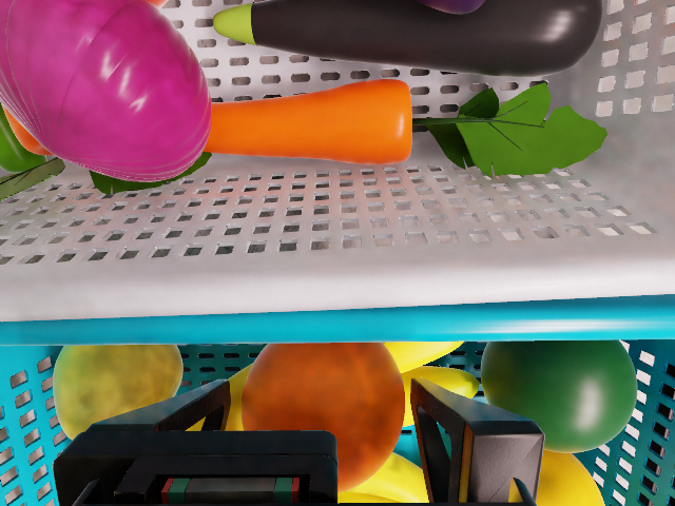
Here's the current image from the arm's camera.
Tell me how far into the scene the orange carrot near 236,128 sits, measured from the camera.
around 7 inches

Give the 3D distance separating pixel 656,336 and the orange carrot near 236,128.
around 7 inches

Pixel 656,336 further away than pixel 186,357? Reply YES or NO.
NO

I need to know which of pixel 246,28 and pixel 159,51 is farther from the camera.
pixel 246,28

